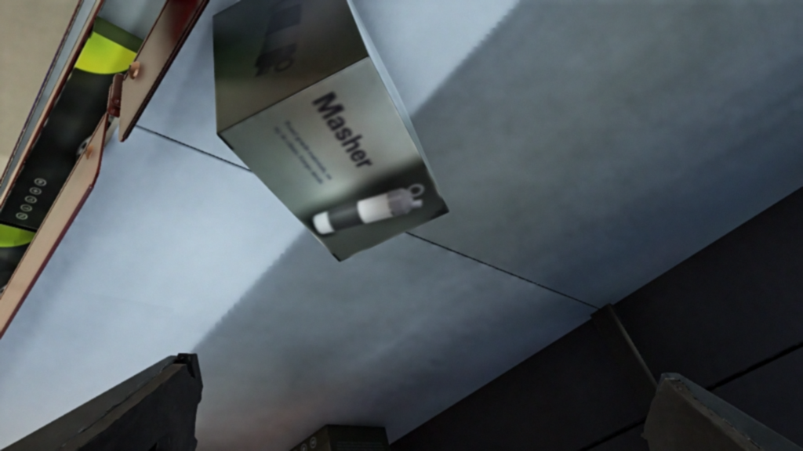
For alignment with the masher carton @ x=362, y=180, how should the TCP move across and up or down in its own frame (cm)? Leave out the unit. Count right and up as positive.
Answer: [-3, -3]
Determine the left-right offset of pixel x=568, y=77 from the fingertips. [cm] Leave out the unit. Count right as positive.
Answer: 10
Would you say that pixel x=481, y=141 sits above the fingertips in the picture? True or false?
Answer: true
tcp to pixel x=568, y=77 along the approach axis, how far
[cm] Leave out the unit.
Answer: 30
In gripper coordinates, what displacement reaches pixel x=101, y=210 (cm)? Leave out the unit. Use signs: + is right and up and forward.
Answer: [-22, -9, 23]
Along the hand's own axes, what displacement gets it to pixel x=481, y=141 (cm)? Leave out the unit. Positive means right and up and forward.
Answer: [4, -6, 30]
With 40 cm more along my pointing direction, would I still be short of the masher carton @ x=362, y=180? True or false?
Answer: false
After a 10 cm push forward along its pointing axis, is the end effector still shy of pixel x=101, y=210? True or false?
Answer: true
